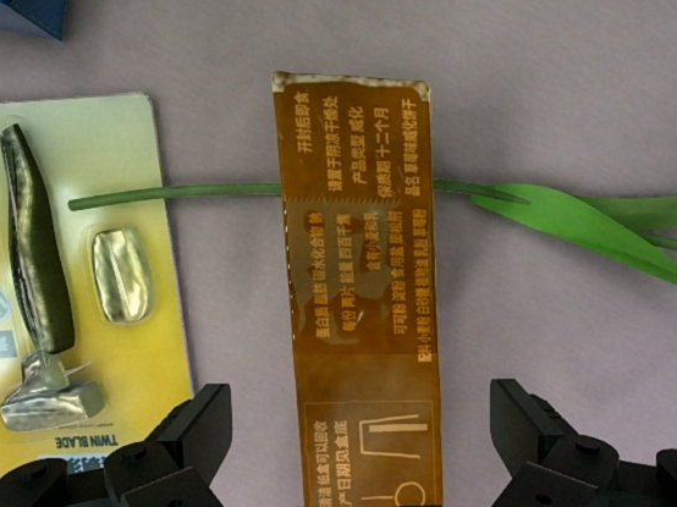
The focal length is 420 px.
Up-down offset from the TCP line to the red tulip at pixel (538, 211), per the wrist camera in inches?
Answer:
up by 2.5
How far is it, along the gripper's heading, from the fingertips to the yellow razor package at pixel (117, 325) in inches?
Answer:
1.4
How far is the surface at (124, 396) from where the fingertips are in inches?
Answer:
4.7
